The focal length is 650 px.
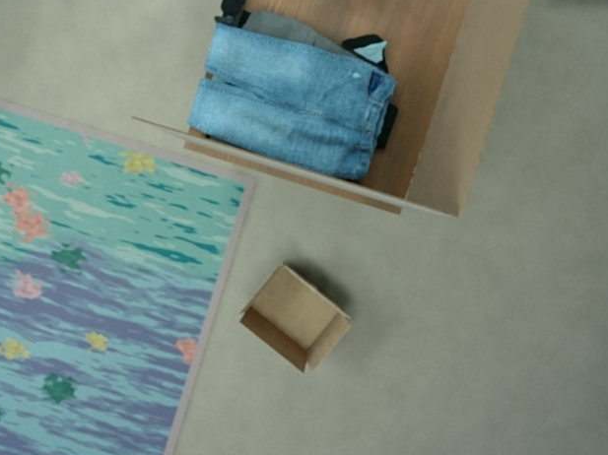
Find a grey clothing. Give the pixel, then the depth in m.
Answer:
(267, 23), 2.271 m

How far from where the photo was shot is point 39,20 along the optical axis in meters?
3.005

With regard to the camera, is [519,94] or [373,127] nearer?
[373,127]

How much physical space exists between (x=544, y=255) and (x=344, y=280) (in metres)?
0.958

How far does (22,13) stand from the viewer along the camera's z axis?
300.2 centimetres

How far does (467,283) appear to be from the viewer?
3.100 m

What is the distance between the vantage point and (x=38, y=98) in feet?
9.930

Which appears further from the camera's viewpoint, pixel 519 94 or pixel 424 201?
pixel 519 94

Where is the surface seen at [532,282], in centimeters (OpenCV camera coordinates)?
(108.9, 26.1, 310.3)

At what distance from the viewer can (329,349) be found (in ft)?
9.156

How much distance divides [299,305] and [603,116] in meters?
1.686

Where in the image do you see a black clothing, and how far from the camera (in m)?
(383, 141), 2.304 m

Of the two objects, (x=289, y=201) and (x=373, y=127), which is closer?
(x=373, y=127)

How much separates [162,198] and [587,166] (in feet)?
6.588

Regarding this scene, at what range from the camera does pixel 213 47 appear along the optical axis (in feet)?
7.502

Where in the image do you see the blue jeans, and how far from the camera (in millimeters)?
(344, 101), 2260 millimeters

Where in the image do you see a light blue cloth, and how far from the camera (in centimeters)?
[371, 52], 227.6 centimeters

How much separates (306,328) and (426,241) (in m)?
0.699

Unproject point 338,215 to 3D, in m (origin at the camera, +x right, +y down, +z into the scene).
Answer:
(0.163, -0.058, 3.074)

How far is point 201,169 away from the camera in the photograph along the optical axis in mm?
3047

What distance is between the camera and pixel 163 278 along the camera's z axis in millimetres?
3076
